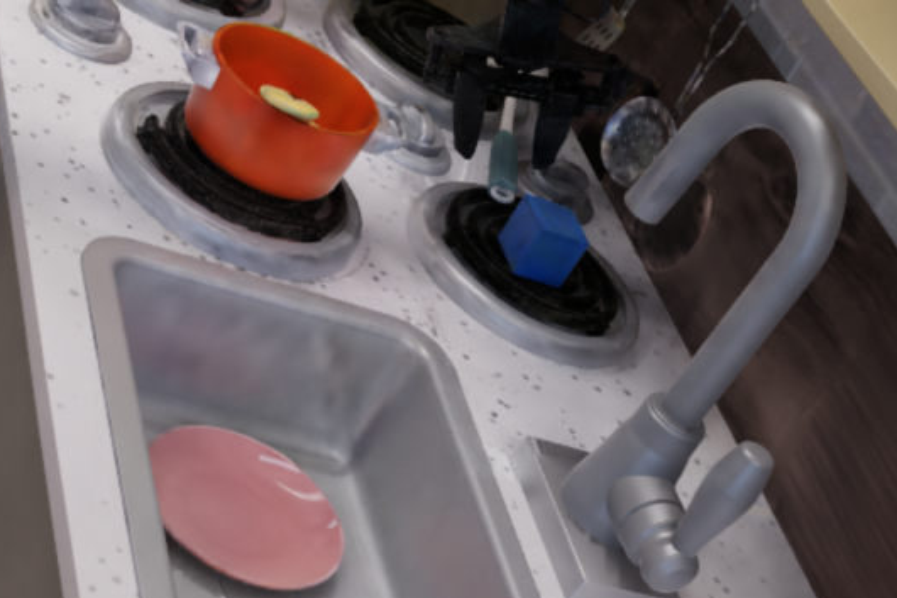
[INFO] the blue cube real width: 4.1 cm
[INFO] the tap lever real width: 2.1 cm
[INFO] the orange pot at x=263, y=163 depth value: 86.1 cm
